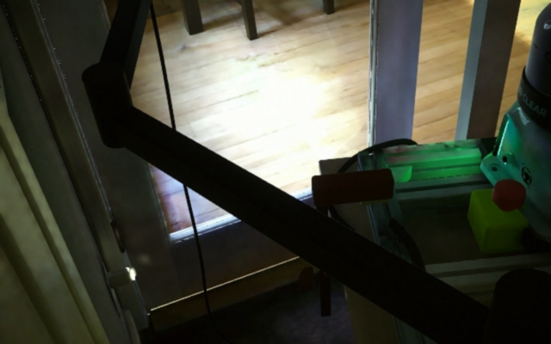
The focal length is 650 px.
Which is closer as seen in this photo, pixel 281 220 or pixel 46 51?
pixel 281 220

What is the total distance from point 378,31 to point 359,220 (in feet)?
2.019

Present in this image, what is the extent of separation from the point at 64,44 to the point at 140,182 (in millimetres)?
367

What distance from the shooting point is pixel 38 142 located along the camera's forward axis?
0.941m

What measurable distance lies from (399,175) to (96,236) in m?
0.778

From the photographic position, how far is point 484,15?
1242 mm

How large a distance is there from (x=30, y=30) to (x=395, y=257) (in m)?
0.929

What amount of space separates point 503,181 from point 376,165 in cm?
19.5

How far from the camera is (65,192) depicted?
1.106 metres

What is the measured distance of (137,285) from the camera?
1.629 metres

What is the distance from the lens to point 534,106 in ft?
2.606

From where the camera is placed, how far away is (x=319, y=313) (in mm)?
1693

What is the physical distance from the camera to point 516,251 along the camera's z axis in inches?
33.71

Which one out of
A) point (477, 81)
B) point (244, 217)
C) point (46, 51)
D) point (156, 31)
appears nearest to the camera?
point (244, 217)

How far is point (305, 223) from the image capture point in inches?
14.96

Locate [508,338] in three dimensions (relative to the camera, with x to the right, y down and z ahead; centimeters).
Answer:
(10.3, 7.4, 29.0)

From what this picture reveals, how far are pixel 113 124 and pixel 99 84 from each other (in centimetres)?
3.4

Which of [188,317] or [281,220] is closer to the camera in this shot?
[281,220]

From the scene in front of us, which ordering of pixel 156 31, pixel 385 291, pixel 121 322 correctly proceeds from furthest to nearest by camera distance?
pixel 121 322
pixel 156 31
pixel 385 291

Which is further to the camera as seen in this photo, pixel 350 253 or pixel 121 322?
pixel 121 322

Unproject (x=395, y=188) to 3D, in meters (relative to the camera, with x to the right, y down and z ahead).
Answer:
(0.166, 0.023, 0.904)

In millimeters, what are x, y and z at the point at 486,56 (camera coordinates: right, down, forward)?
(425, -233, 1317)

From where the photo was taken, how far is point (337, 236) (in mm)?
370
